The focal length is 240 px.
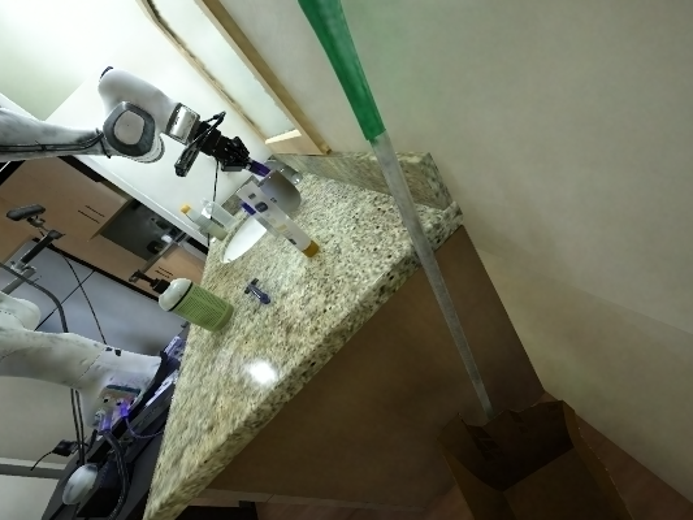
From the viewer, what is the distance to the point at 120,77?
525 millimetres

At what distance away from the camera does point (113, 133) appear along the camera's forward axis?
0.531 meters

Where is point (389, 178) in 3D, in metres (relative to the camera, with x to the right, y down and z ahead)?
(0.042, -0.081, 0.240)

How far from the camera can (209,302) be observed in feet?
1.585

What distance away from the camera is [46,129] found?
0.541 metres

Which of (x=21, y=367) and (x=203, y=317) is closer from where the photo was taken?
(x=203, y=317)

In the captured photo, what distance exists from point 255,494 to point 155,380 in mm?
475

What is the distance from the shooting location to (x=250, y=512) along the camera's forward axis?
104.4 cm

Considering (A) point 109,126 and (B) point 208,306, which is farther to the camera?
(A) point 109,126

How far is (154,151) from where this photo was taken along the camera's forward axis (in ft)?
1.974

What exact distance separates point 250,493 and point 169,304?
1.110 feet

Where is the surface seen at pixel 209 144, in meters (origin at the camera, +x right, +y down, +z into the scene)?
(-0.358, -0.303, 0.636)

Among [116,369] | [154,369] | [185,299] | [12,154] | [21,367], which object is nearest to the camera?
[185,299]

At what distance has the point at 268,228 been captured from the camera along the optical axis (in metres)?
0.630

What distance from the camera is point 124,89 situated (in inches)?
20.84

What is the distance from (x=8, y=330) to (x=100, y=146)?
45.9 cm

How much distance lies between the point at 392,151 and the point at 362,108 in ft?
0.147
